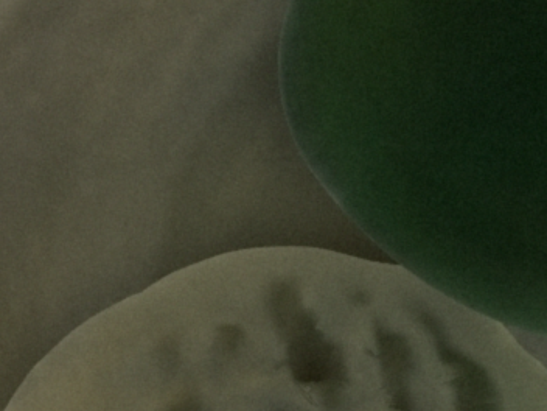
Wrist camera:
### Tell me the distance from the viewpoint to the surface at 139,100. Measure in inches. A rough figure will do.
5 in.

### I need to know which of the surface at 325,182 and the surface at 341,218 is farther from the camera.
The surface at 341,218.

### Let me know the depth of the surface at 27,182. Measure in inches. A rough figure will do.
5 in.

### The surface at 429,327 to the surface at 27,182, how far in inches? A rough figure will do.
2 in.

